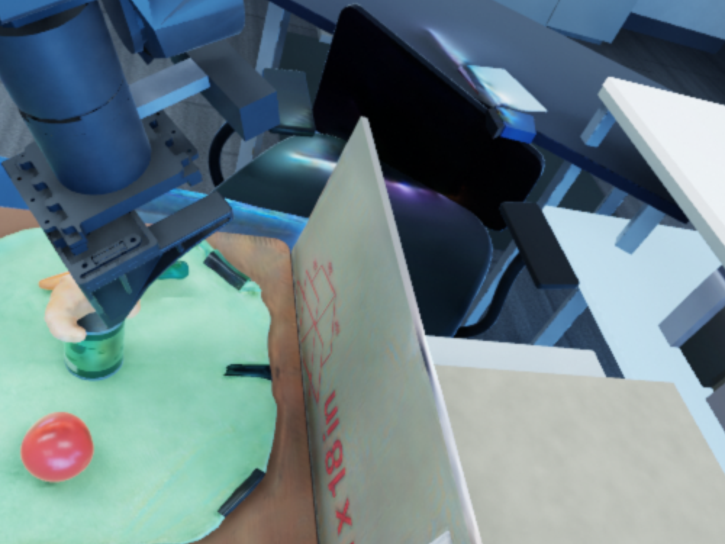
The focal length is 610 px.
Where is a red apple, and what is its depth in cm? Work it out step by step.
Location: (61, 447)
Endpoints: (33, 424), (81, 472)
Span in the image = √((81 - 33)² + (472 - 424)²) = 68 px
Real span ≈ 4.4 cm
Distance from the camera = focal length × real span / span in the image = 610 × 4.4 / 68 = 39.5 cm
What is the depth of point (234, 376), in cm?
51.7
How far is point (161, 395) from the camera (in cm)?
48.6
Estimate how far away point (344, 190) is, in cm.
54.4
